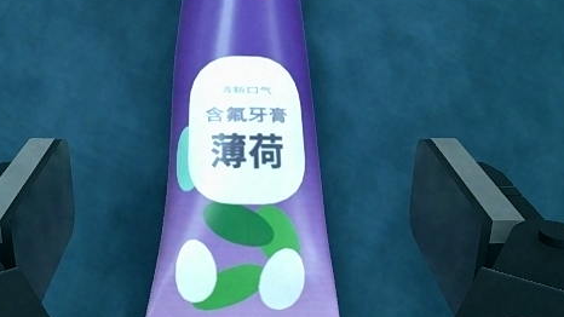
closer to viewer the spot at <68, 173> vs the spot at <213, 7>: the spot at <68, 173>
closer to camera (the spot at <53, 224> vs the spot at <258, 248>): the spot at <53, 224>
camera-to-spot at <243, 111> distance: 160 mm
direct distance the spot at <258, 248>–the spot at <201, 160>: 25 mm
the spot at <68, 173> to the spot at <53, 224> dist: 14 mm
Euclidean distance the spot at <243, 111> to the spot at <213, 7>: 26 mm
